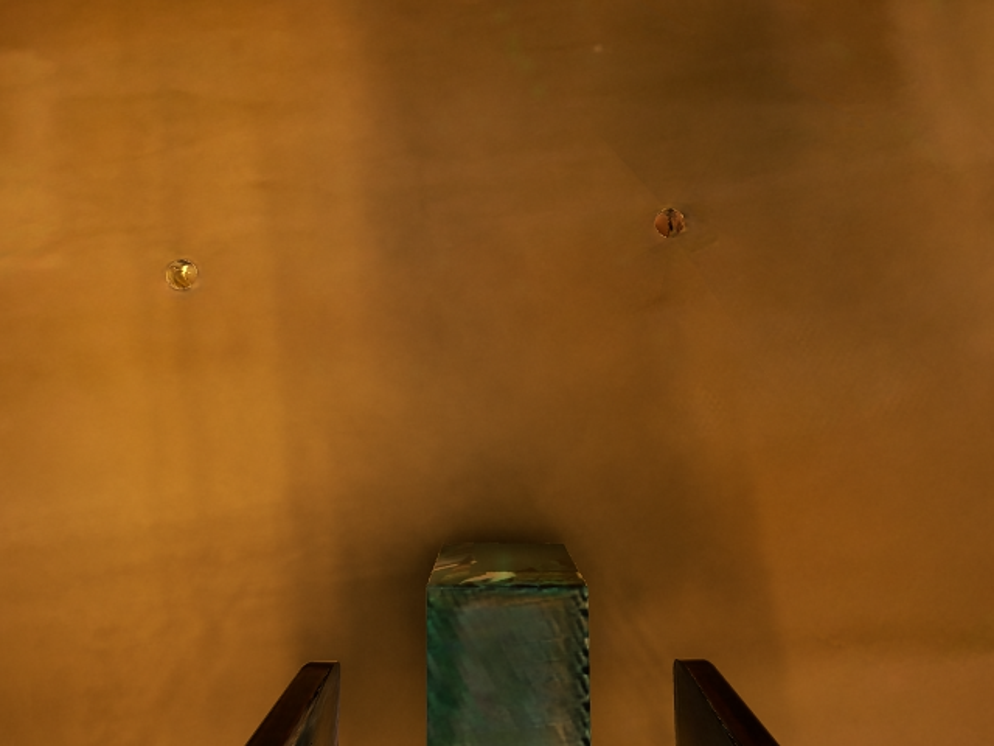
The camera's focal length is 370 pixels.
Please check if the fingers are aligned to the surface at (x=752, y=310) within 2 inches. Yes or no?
no
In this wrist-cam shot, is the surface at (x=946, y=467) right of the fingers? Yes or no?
yes
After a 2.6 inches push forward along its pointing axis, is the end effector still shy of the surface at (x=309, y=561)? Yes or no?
no
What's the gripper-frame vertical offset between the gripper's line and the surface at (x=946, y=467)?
up 1.6 inches
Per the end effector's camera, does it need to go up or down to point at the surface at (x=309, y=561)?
up
